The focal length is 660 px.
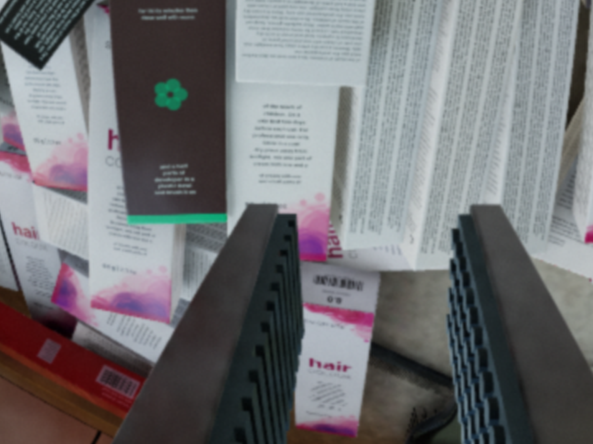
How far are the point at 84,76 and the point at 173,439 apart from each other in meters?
0.29

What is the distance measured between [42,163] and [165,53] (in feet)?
0.48

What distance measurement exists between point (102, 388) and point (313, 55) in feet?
1.03

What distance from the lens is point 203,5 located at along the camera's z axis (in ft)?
0.75

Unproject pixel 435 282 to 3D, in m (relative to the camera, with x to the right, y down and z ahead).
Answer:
(0.086, 0.038, 0.402)

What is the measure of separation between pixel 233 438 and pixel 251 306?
0.02m

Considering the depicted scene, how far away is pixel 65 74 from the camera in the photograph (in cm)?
31.0

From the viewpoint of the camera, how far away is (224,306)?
7.6cm

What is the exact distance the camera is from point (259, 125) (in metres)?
0.26

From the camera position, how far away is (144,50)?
0.24 meters

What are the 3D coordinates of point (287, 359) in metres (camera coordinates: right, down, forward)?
(-0.001, 0.019, 0.088)

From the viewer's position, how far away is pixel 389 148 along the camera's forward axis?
0.27m

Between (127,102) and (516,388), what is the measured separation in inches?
8.52

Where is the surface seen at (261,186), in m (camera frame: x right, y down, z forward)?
(-0.015, -0.015, 0.280)

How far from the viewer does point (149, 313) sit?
0.34m

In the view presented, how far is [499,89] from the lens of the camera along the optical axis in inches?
9.79

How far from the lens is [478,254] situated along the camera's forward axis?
0.09 meters

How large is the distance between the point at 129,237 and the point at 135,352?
0.16 m
